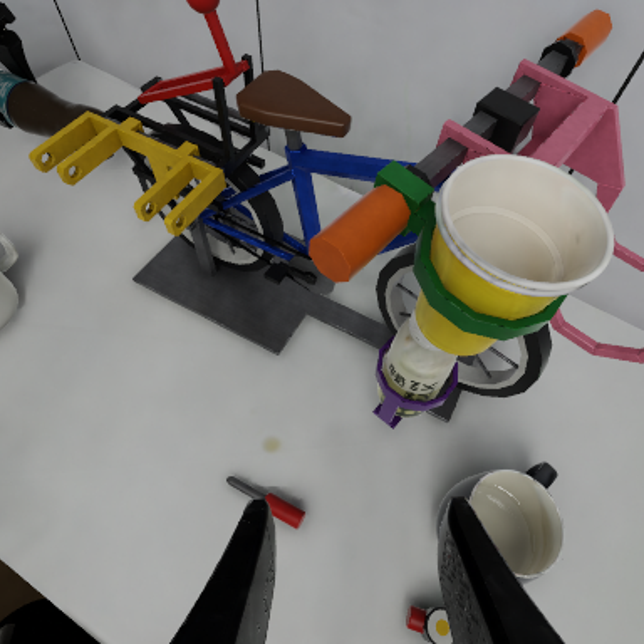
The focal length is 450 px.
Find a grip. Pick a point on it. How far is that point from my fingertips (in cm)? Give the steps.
Where the fingertips would meet: at (358, 525), depth ≈ 11.5 cm
Grip: at (349, 240), depth ≈ 19.7 cm
Ahead = object depth - fingertip depth = 19.7 - 11.5 = 8.2 cm
Right of the fingertips ≈ -0.1 cm
Down from the fingertips ≈ -8.8 cm
Straight-line distance = √(ahead² + right² + down²) = √(8.2² + (-0.1)² + (-8.8)²) = 12.0 cm
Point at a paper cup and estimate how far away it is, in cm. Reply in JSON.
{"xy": [525, 208], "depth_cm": 22.2}
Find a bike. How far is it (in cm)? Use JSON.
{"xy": [233, 275], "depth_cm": 55.6}
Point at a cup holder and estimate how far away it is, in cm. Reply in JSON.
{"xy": [433, 290], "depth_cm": 20.4}
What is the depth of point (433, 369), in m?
0.348
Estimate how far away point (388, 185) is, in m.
0.220
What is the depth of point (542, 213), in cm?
21.9
